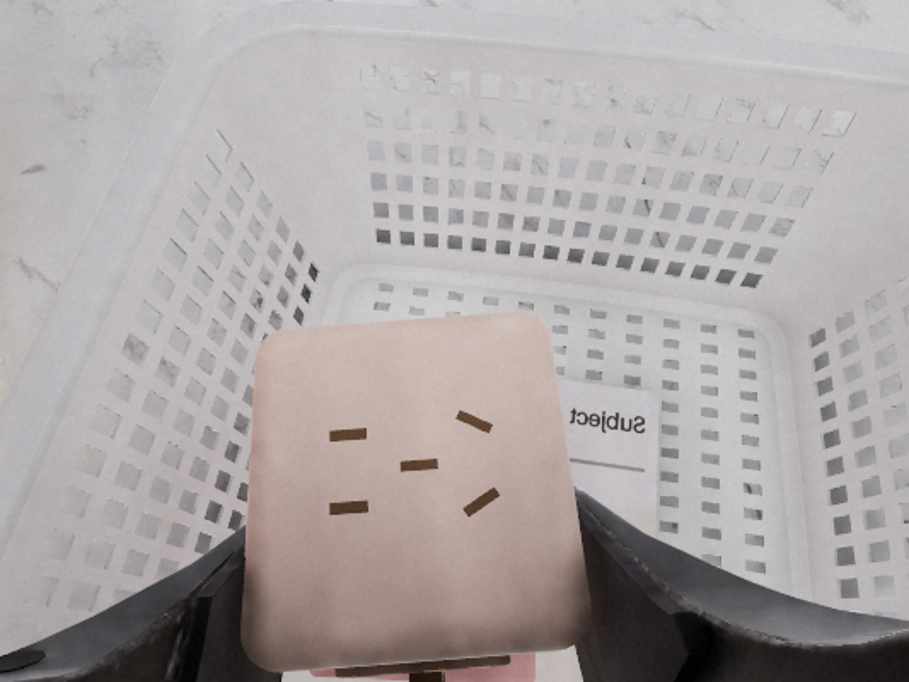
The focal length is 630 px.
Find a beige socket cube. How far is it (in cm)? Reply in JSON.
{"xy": [353, 543], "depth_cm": 10.3}
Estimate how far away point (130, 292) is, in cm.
17.0
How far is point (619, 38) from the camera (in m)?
0.197
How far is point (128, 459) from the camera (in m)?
0.172
